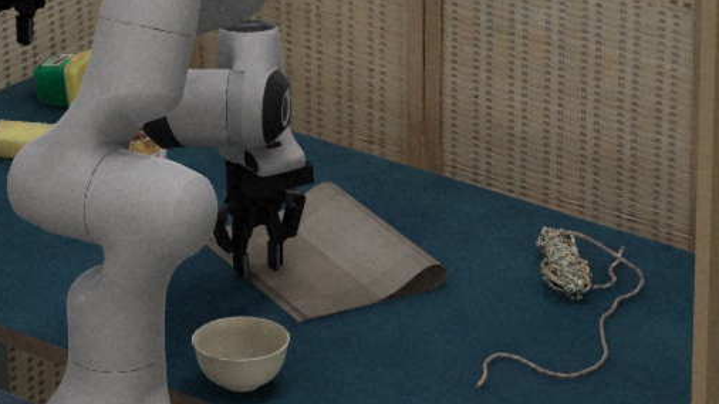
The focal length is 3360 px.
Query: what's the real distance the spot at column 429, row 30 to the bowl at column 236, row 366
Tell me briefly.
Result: I get 3.5 feet.
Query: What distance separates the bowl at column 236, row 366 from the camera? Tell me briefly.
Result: About 13.2 feet from the camera.
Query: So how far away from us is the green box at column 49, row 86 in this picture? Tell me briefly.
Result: Approximately 16.0 feet.
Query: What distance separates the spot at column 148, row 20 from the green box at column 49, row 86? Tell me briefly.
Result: Around 3.9 feet.
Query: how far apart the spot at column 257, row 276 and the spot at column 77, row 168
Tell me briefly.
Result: approx 2.2 feet
